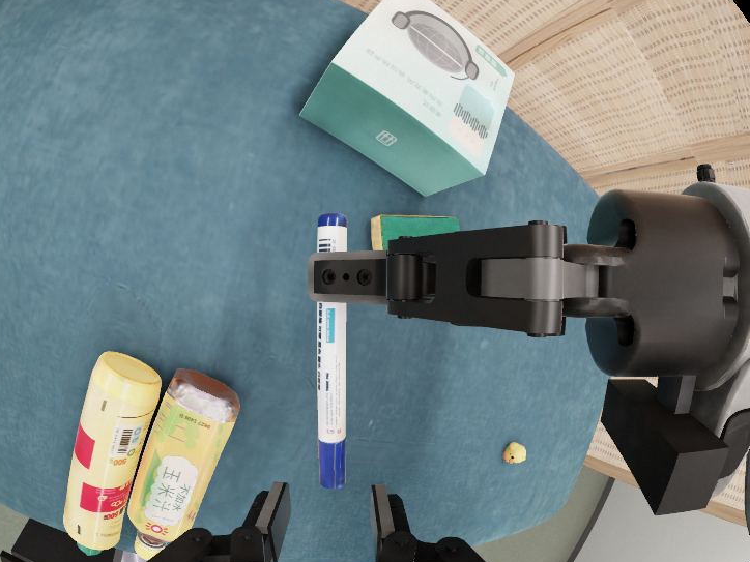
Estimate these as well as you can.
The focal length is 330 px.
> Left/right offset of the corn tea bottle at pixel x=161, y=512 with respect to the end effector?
5.7 inches to the left
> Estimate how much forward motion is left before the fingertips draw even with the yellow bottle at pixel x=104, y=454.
1.7 inches
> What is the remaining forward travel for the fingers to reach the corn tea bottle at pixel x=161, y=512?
2.3 inches
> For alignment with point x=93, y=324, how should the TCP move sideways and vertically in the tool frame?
8.3 inches to the left, 2.8 inches up
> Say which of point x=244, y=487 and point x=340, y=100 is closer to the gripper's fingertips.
point x=244, y=487
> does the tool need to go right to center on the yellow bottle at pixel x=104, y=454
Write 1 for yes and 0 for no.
0
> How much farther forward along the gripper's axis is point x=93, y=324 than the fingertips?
3.5 inches
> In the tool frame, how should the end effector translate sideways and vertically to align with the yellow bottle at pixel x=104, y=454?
7.0 inches to the left, 0.9 inches down
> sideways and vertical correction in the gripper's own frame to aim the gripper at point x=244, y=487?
3.8 inches to the left, 3.9 inches down
